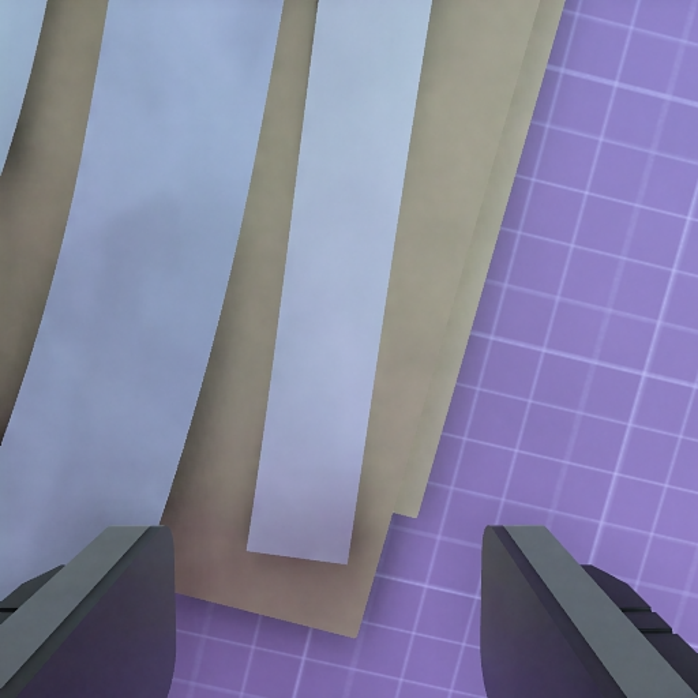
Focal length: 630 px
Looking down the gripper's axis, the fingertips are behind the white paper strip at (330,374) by 0.040 metres.
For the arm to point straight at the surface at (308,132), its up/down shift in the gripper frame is 0.067 metres up.
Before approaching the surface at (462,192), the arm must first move 0.023 metres right and 0.057 metres up.
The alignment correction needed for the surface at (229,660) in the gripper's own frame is 0.021 metres left and 0.033 metres down.
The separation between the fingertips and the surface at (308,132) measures 0.078 metres.
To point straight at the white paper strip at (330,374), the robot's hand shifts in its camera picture up.
